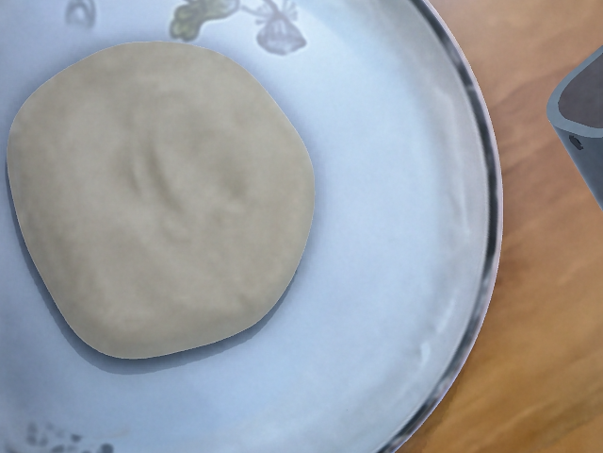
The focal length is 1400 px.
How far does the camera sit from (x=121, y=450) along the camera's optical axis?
0.703 meters

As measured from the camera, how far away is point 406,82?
748mm

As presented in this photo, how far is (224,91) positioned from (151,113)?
3.9 cm

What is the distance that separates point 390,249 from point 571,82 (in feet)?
1.117

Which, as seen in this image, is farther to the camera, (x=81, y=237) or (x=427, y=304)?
(x=427, y=304)

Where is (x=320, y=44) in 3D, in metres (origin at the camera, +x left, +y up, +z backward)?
(-0.010, 0.097, -0.750)

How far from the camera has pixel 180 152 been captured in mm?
699

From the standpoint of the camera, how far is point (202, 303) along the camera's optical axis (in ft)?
2.252

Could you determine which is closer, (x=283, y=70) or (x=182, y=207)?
(x=182, y=207)

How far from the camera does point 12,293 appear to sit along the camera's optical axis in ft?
2.338

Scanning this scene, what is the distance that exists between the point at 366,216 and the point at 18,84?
0.194 metres

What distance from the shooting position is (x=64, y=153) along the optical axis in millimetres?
688

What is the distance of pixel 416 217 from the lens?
73.7 centimetres

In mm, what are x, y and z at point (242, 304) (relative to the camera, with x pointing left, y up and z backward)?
(29, -38, -694)

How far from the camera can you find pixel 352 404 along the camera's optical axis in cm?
71.5

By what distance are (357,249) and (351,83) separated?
89 mm

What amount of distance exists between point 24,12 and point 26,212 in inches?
4.48

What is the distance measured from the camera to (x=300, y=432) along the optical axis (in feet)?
2.333

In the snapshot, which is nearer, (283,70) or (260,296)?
(260,296)

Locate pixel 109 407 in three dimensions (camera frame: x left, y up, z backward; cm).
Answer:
(9.6, -9.1, -70.6)
